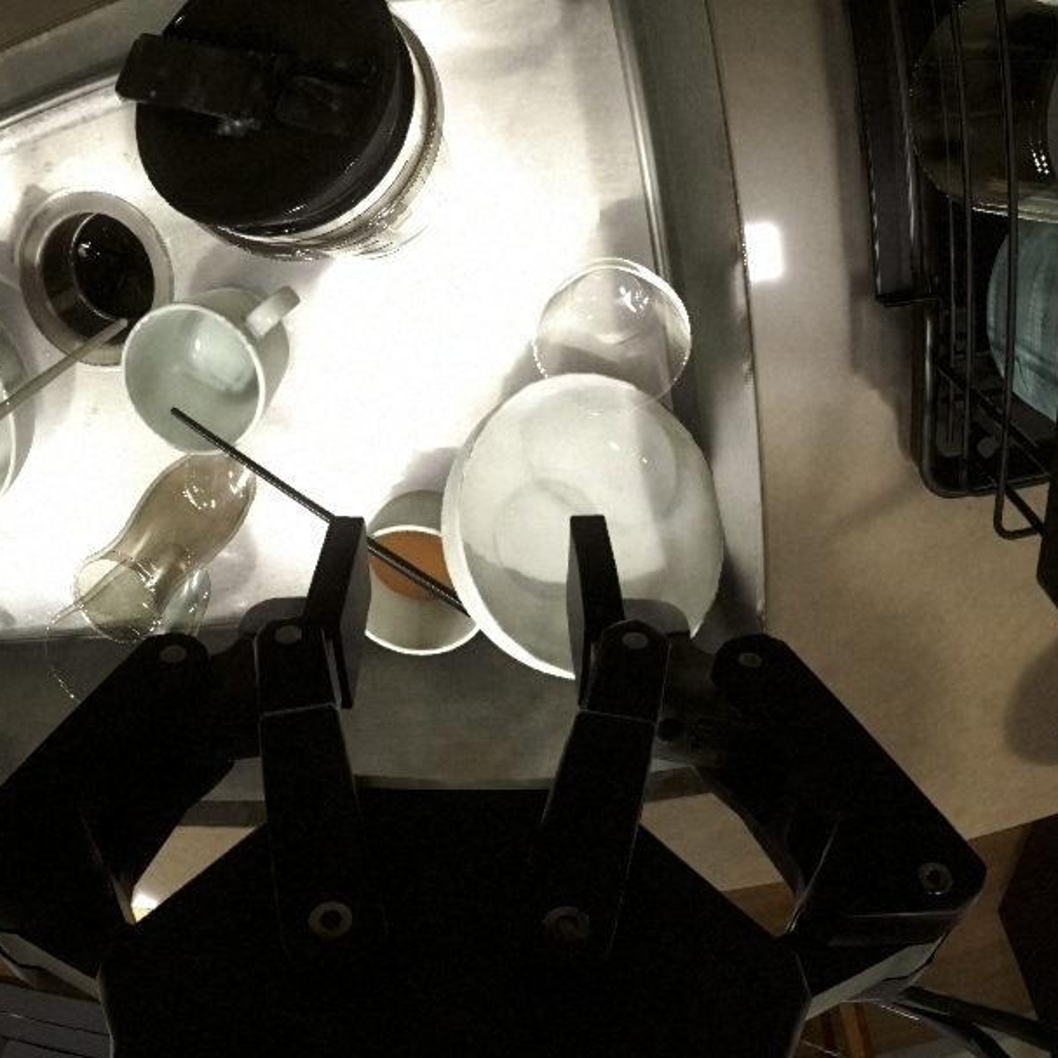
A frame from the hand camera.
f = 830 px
the small glass at (630, 328) how wide
=> About 7.5 cm across.
How much distance separates the camera from the small glass at (630, 328)?
=> I'd say 45.6 cm.
